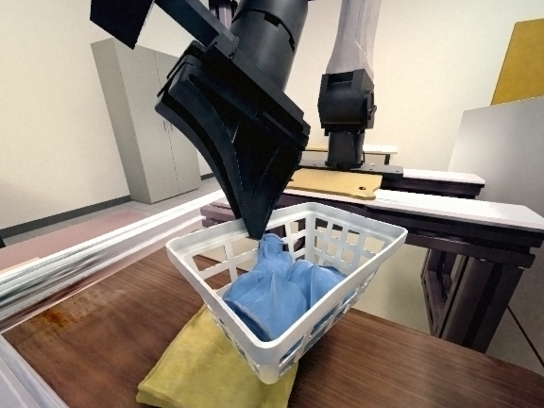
Operator: The white plastic basket @ <267, 355> is how far from the camera?
Robot: 7.3 cm
Operator: Which one is more in the foreground, pixel <110, 376> or pixel <455, 252>?
Robot: Pixel <110, 376>
Operator: Camera distance of pixel <457, 288>?
Robot: 25.2 cm
Operator: I want the one farther from the camera, pixel <212, 25> or pixel <501, 263>.
Robot: Pixel <501, 263>
Operator: What distance is there between pixel <212, 25> and the white plastic basket @ <267, 355>?
Robot: 18.7 cm
Operator: Not the pixel distance, the real one: how far is pixel <218, 364> from pixel <455, 252>?
Robot: 25.6 cm
Operator: is pixel <218, 364> closer than 40 cm to the camera
Robot: Yes
